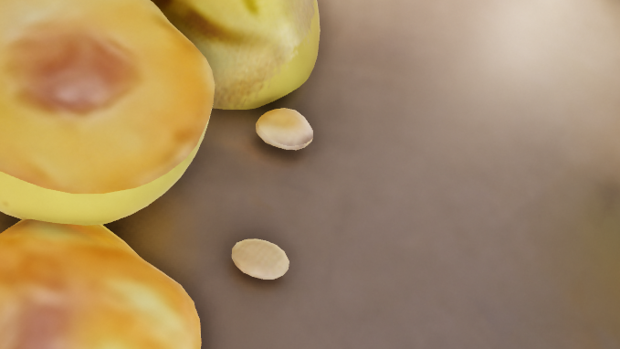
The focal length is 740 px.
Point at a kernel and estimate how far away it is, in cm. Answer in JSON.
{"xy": [272, 131], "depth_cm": 16.9}
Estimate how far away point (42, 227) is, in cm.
12.5
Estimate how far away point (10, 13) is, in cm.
13.9
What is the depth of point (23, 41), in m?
0.136
